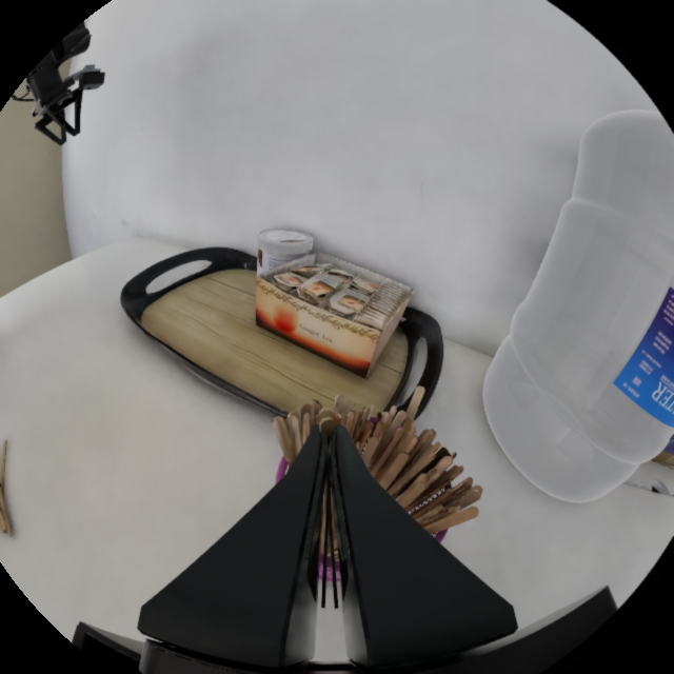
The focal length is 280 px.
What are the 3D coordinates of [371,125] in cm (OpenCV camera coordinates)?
(5.0, -30.8, 32.4)

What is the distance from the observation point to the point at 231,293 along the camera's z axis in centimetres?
43.1

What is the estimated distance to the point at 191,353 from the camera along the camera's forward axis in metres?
0.303

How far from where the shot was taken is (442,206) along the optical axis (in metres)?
0.349

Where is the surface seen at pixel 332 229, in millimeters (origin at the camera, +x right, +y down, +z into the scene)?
(-8, -176, 432)

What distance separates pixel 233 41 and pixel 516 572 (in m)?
0.865

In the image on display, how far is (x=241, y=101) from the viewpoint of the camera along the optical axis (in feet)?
1.179

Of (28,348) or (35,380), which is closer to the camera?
(35,380)

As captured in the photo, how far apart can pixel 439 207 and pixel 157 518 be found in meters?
0.477

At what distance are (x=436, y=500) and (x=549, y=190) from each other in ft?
1.329

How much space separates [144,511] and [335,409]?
181 millimetres

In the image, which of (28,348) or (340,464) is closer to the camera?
(340,464)

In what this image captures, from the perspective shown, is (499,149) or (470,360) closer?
(499,149)

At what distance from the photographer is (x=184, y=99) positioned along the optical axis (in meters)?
0.383

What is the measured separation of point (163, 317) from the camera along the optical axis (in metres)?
0.347

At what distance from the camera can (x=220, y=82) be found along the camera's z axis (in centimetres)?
34.6

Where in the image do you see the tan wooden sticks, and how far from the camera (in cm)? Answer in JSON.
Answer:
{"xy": [390, 448], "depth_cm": 14.9}

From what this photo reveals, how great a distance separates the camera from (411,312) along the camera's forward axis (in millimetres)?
434
